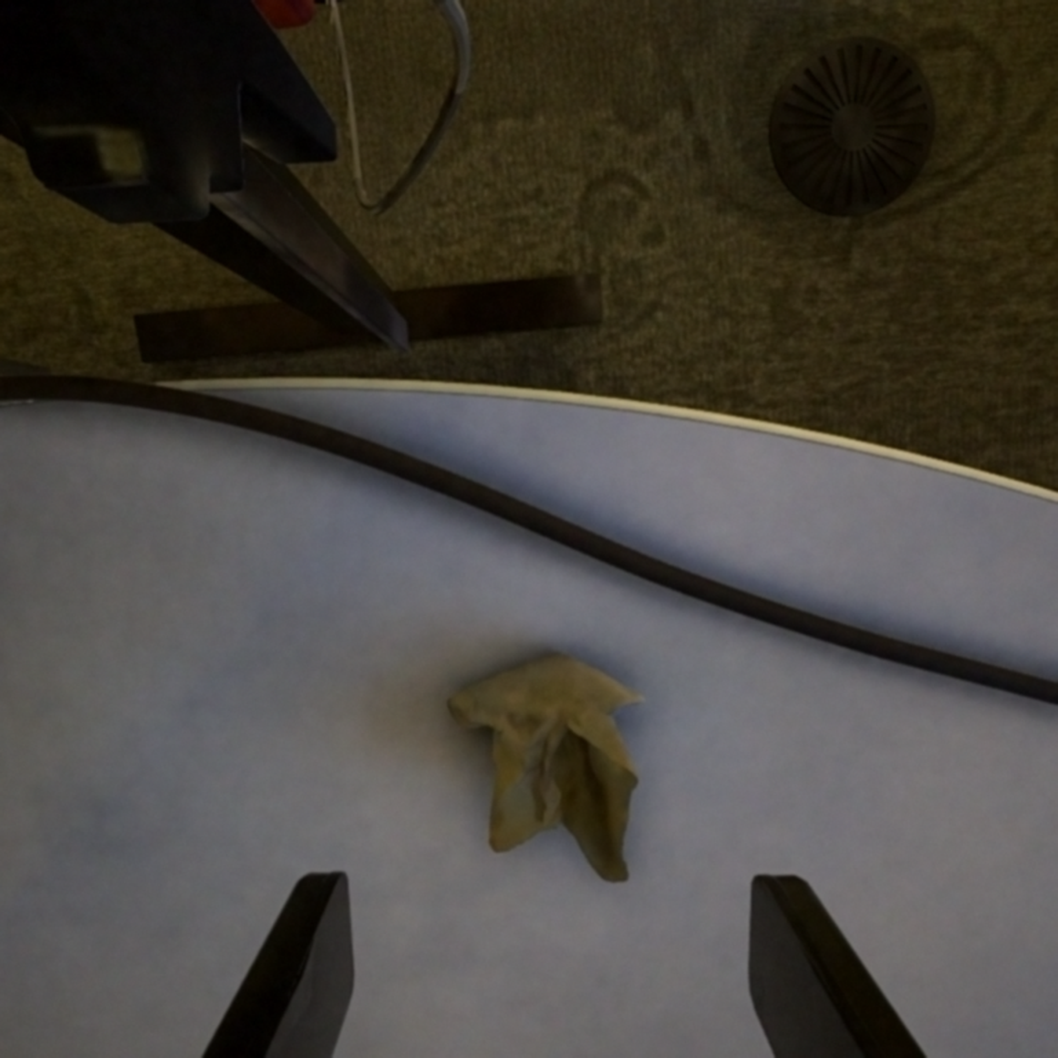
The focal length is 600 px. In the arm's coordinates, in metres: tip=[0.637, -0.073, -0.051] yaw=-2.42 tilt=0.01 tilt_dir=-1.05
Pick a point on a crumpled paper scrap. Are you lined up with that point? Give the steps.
Crumpled paper scrap: at (557, 756)
Going straight down, the gripper lands at: (544, 765)
Offset right in the image ≈ 0.004 m
Offset up in the image ≈ 0.000 m
Image right, in the arm's axes = (cos(yaw), sin(yaw)) = (cos(-2.42), sin(-2.42)) = (-0.751, -0.661)
Image up, in the arm's axes = (-sin(yaw), cos(yaw)) = (0.661, -0.751)
Move = offset right * image right + offset up * image up = 0.004 * (-0.751, -0.661) + 0.000 * (0.661, -0.751) = (-0.003, -0.003) m
New position = tip + move = (0.637, -0.073) + (-0.003, -0.003) = (0.634, -0.076) m
Distance to move = sqrt((-0.003)^2 + (-0.003)^2) = 0.004 m
Lined up (within 0.02 m)? 0.004 < 0.02, so yes
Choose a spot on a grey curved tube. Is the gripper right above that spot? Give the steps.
Grey curved tube: at (462, 57)
Going straight down, the gripper lands at: (544, 765)
Offset right in the image ≈ -0.023 m
Offset up in the image ≈ 0.181 m
Image right, in the arm's axes = (cos(yaw), sin(yaw)) = (cos(-2.42), sin(-2.42)) = (-0.751, -0.661)
Image up, in the arm's axes = (-sin(yaw), cos(yaw)) = (0.661, -0.751)
Move = offset right * image right + offset up * image up = -0.023 * (-0.751, -0.661) + 0.181 * (0.661, -0.751) = (0.137, -0.121) m
New position = tip + move = (0.637, -0.073) + (0.137, -0.121) = (0.774, -0.194) m
Distance to move = sqrt(0.137^2 + (-0.121)^2) = 0.183 m
Lined up (within 0.02 m)? 0.183 >= 0.02, so no
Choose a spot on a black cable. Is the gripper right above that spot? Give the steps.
Black cable: at (251, 422)
Going straight down, the gripper lands at: (544, 765)
Offset right in the image ≈ -0.069 m
Offset up in the image ≈ 0.079 m
Image right, in the arm's axes = (cos(yaw), sin(yaw)) = (cos(-2.42), sin(-2.42)) = (-0.751, -0.661)
Image up, in the arm's axes = (-sin(yaw), cos(yaw)) = (0.661, -0.751)
Move = offset right * image right + offset up * image up = -0.069 * (-0.751, -0.661) + 0.079 * (0.661, -0.751) = (0.104, -0.014) m
New position = tip + move = (0.637, -0.073) + (0.104, -0.014) = (0.741, -0.087) m
Distance to move = sqrt(0.104^2 + (-0.014)^2) = 0.105 m
Lined up (within 0.02 m)? 0.105 >= 0.02, so no
